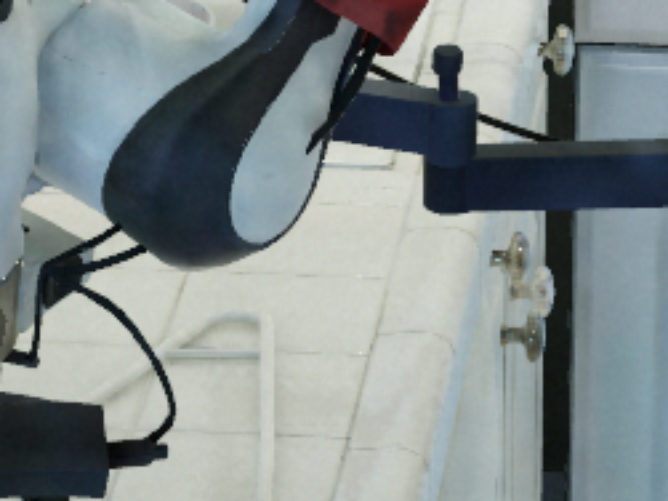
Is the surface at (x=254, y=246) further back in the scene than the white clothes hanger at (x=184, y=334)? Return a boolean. False
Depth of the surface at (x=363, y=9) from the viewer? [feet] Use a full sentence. The camera is separated from the surface at (x=363, y=9) by 8 ft.
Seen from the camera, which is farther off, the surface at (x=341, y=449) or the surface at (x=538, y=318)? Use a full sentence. When the surface at (x=341, y=449) and the surface at (x=538, y=318) are compared by camera distance, the farther is the surface at (x=538, y=318).
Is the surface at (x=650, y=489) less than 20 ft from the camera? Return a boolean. True
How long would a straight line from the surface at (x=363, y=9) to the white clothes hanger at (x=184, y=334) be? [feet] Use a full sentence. distance from the surface at (x=363, y=9) to the white clothes hanger at (x=184, y=334) is roughly 2 ft
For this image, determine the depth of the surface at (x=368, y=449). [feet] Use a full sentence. The camera is separated from the surface at (x=368, y=449) by 10 ft.
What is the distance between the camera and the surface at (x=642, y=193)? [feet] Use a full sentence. The depth of the surface at (x=642, y=193) is 9 ft.
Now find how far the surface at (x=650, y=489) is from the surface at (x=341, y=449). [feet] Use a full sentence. The direct distance between the surface at (x=341, y=449) and the surface at (x=650, y=489) works out to 4 ft.
